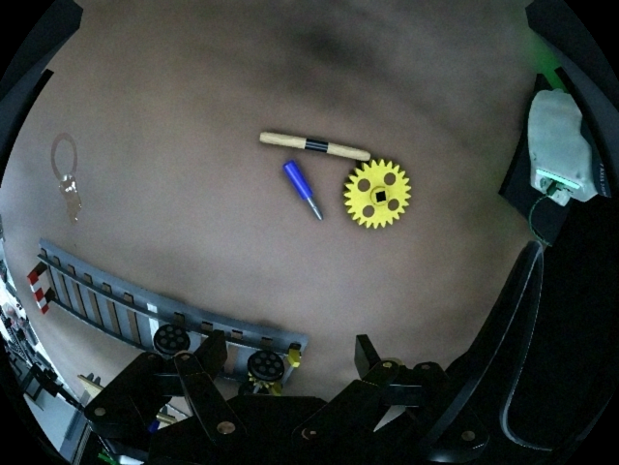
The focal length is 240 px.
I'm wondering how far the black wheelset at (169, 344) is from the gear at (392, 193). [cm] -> roughly 32.8 centimetres
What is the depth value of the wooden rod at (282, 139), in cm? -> Close to 21.2 centimetres.
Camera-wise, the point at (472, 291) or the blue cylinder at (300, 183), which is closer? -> Closer: the blue cylinder at (300, 183)
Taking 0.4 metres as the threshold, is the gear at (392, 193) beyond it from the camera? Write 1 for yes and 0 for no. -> 0
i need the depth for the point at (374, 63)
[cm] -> 19.3 centimetres or so.
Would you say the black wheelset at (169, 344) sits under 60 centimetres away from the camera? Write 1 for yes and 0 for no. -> 1
